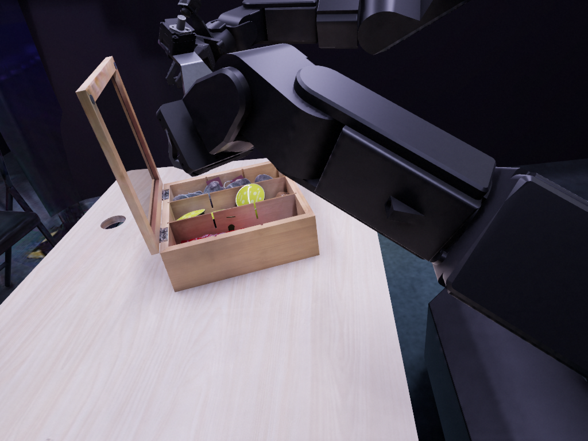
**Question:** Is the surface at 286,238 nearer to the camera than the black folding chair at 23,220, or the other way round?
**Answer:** The surface at 286,238

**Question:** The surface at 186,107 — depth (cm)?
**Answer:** 35.0 centimeters

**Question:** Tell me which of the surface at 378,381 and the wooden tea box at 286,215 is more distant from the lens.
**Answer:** The wooden tea box at 286,215

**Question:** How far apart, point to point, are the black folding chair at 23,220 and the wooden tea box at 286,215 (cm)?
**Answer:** 110.3 centimeters

